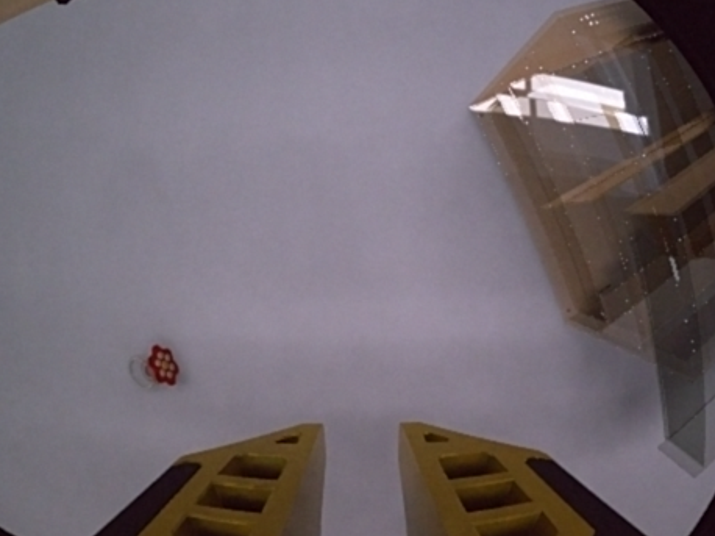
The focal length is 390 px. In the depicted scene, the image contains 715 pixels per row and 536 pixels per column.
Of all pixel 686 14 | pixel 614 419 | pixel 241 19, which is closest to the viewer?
pixel 686 14

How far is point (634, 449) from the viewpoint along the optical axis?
208mm

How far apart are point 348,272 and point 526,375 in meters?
0.118

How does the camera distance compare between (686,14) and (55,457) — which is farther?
(55,457)

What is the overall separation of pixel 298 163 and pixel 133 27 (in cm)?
14.8

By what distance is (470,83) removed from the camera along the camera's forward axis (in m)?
0.185

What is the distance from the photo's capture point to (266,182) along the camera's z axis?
0.191 meters

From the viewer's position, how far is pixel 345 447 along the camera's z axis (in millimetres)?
205

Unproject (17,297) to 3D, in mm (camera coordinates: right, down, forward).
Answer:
(-239, 23, 198)

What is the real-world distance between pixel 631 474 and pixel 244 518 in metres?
0.300

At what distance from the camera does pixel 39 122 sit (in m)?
0.186

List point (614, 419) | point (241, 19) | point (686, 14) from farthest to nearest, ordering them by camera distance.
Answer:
point (614, 419) > point (241, 19) > point (686, 14)

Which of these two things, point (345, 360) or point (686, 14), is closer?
point (686, 14)

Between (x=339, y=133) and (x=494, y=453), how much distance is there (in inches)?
6.50

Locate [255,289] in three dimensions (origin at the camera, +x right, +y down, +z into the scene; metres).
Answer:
(-0.053, 0.012, 0.196)

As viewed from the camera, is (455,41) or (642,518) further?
(642,518)

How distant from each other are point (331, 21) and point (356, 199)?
102 mm

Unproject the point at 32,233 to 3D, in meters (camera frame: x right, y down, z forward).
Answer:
(-0.218, -0.021, 0.193)

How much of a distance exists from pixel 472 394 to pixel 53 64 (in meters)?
0.346

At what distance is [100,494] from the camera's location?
21.2 cm

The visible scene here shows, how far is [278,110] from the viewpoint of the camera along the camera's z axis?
0.614 feet

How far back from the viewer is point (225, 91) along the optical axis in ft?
0.610

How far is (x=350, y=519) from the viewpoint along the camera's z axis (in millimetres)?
210
